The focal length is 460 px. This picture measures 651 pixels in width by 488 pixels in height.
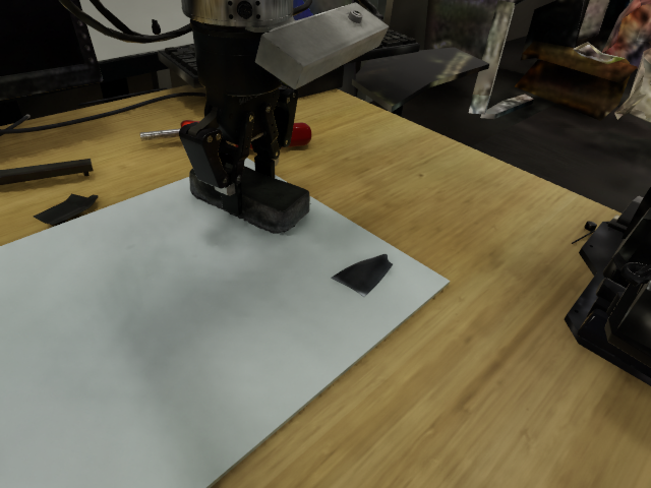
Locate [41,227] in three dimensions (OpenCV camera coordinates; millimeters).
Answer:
(-273, -16, 441)

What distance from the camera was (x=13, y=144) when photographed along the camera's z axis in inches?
22.03

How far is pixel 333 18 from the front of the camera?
0.357 metres

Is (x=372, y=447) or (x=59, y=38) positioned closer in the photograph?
(x=372, y=447)

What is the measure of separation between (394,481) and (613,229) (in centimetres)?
38.1

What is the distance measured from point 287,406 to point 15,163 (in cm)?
44.5

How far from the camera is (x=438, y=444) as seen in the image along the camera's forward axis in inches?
11.72

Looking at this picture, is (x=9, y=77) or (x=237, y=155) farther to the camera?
(x=9, y=77)

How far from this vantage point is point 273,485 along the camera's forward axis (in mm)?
271

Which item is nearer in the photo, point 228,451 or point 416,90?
point 228,451

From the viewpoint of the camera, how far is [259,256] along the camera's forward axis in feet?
1.388

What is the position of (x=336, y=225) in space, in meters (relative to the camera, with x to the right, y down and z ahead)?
(0.011, -0.019, 0.470)

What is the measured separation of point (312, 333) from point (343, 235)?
131mm

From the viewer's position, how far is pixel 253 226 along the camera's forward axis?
18.06 inches

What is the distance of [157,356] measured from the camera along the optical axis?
0.330 m

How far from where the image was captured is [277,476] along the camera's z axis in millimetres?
275

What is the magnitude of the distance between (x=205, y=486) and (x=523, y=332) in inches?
10.50
